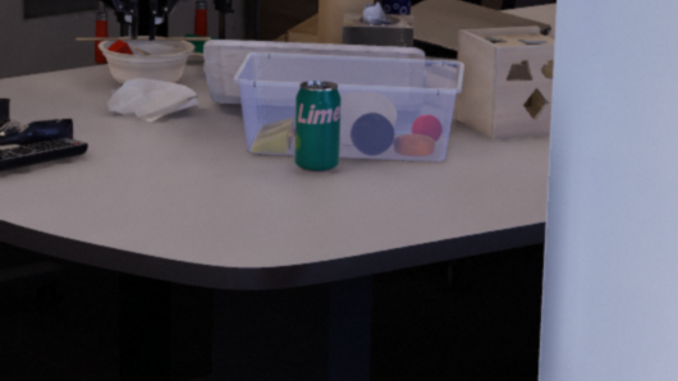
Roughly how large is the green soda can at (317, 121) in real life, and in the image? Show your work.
Actual size: about 13.3 cm
Opposite edges: (316, 172), (318, 80)
Size in the image = sqrt((318 - 316)^2 + (172 - 80)^2) = 92 px
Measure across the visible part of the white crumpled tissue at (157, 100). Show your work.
Actual size: about 12.4 cm
Opposite edges: (110, 93), (190, 106)
Size in the image = sqrt((190 - 110)^2 + (106 - 93)^2) = 81 px
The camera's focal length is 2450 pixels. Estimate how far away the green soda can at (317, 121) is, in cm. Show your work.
Depth = focal length * actual size / size in the image = 2450 * 13.3 / 92 = 354.2 cm
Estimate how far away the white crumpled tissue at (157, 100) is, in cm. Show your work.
Depth = focal length * actual size / size in the image = 2450 * 12.4 / 81 = 375.1 cm
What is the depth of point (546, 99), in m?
3.725
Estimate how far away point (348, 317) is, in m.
3.620
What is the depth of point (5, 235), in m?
3.172
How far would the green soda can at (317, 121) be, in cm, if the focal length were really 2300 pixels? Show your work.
Depth = focal length * actual size / size in the image = 2300 * 13.3 / 92 = 332.5 cm
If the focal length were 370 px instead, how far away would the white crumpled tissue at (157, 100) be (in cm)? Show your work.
Depth = focal length * actual size / size in the image = 370 * 12.4 / 81 = 56.6 cm
